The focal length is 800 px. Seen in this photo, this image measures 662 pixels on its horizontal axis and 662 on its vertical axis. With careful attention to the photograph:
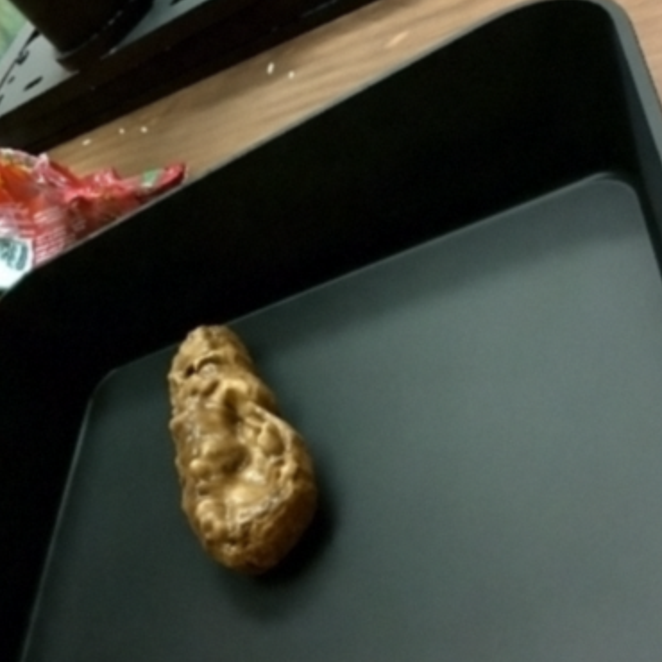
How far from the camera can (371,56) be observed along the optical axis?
0.286m

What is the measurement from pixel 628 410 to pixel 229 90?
0.235m

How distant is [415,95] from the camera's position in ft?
0.601

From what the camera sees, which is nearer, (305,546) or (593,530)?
(593,530)

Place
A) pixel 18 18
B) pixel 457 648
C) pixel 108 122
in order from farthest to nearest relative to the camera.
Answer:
pixel 18 18
pixel 108 122
pixel 457 648

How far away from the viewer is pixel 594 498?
5.80 inches

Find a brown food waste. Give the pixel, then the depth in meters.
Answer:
(240, 523), 0.163 meters

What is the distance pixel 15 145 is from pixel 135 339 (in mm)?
246

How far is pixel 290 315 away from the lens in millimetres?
220

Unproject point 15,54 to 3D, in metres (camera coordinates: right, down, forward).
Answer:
(-0.189, -0.166, 0.459)

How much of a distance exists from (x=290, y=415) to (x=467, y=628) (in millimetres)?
70

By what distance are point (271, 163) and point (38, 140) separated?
275mm

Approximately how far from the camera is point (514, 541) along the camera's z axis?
0.150 metres

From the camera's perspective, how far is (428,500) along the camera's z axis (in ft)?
0.538

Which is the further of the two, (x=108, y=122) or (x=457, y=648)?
(x=108, y=122)

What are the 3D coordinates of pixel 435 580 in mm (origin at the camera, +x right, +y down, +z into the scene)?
(19, 46, 153)

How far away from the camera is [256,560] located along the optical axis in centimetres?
16.3

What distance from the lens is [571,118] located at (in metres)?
0.183
